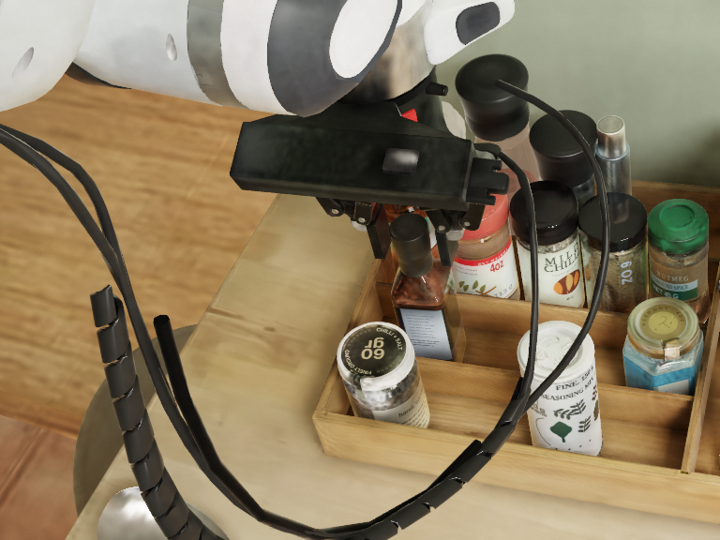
Operator: Along the viewing direction, how far away is point x=517, y=45, in meters? Number only.
Robot: 1.019
Operator: If you measured from the camera, would point x=156, y=79 or point x=646, y=505 be closer?
Robot: point x=156, y=79
Operator: I want to know how far point x=576, y=322 is from the camera. (Unit: meters) Number only.
Robot: 0.983
Operator: Need to know the nearer one: point x=463, y=538 or point x=272, y=128.
Robot: point x=272, y=128
Operator: How far off is point x=402, y=13 from whoever took this picture, in meters? Number only.
Robot: 0.733
